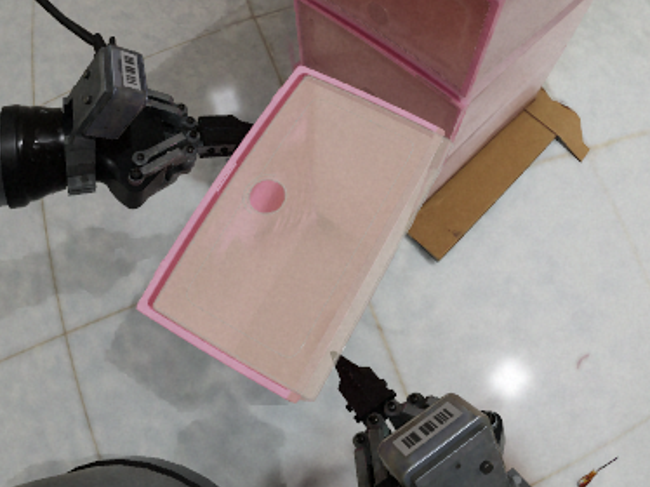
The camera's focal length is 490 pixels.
Measure the straight-line distance from the pink plastic box seen at <362, 167> to the point at <379, 409>. Answer in mm.
Answer: 150 millimetres
Is the pink plastic box seen at <362, 167> set back farther from the camera than the point at <435, 466>? Return a boolean.
Answer: True
Who is nearer to the camera, the point at <419, 75> or the point at <471, 9>?
Answer: The point at <471, 9>
Would the point at <379, 409> be more than 100 millimetres from the camera in this shot? Return a boolean.
Answer: True
Give the depth of the point at <53, 152> relative to the camera. Answer in mm.
Answer: 264 millimetres
What's the camera depth reading for the point at <325, 42>, in mm?
Answer: 476 millimetres
